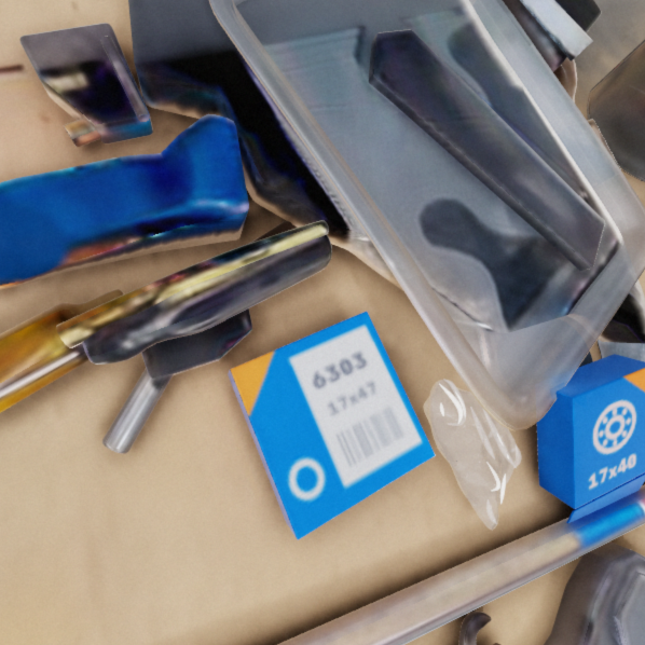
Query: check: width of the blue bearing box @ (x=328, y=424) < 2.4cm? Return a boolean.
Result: False
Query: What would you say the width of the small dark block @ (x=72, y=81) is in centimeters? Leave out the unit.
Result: 3.1
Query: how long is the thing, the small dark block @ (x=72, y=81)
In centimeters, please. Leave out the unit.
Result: 4.6
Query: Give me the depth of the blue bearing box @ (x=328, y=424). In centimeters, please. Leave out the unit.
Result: 10.9
